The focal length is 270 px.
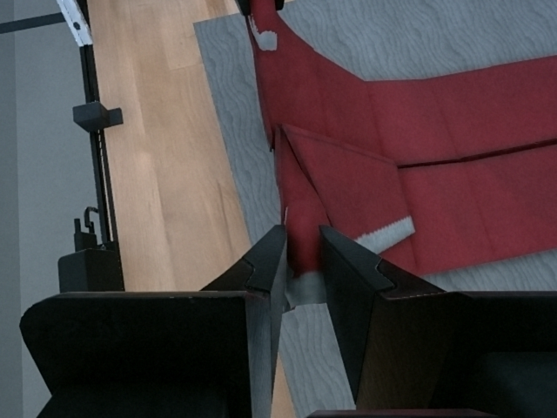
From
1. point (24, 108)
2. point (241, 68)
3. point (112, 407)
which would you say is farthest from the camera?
point (24, 108)

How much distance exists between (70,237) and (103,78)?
105.3 cm

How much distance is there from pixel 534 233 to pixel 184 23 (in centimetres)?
46.7

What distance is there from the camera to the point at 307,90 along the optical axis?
0.175 meters

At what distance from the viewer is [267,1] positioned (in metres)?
0.125

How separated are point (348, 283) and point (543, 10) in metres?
0.417

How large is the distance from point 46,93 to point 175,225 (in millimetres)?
1533

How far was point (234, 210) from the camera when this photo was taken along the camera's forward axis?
0.316 meters

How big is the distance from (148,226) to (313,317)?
0.210m

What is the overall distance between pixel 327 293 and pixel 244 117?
0.211 metres

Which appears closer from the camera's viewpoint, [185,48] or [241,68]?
[241,68]

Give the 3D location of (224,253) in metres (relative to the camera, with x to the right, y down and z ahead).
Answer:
(-0.060, 0.050, 0.304)

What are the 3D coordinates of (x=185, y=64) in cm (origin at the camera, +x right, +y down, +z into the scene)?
(-12.3, -19.2, 36.5)

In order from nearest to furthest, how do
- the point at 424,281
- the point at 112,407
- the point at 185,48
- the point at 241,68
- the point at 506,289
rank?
the point at 112,407 → the point at 424,281 → the point at 506,289 → the point at 241,68 → the point at 185,48

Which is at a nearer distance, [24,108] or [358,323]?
[358,323]

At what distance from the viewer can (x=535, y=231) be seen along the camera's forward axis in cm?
22.5

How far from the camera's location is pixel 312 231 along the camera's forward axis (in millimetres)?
94

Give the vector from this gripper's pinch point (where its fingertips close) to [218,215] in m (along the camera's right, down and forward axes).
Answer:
(-0.077, -0.004, 0.205)

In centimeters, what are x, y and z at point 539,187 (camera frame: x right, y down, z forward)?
(22.3, -1.8, 23.4)

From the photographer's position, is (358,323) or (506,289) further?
(506,289)

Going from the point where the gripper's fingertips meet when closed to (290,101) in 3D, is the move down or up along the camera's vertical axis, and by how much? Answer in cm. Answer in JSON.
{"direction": "up", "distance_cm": 7.4}

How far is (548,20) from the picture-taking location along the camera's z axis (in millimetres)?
290

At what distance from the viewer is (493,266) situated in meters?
0.227

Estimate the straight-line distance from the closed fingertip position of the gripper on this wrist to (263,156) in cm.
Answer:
15.6

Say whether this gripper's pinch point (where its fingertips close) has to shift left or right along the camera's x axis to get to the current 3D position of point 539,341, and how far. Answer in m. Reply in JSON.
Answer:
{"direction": "right", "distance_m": 0.025}

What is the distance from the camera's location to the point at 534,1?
0.974ft

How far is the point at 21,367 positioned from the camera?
1.020 metres
